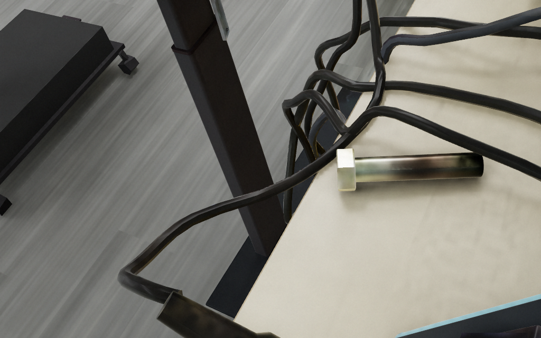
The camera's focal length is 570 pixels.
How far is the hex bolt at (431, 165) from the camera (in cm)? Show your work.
Real span ≈ 5.6 cm
Edge pixels: (337, 170), (483, 163)
Span in pixels = sqrt((483 - 337)^2 + (170 - 163)^2) = 146 px
Distance from the camera = focal length * real span / span in pixels = 570 * 5.6 / 146 = 21.9 cm
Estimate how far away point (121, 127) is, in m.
1.650
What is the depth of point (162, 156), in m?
1.548
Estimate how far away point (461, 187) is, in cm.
22.2
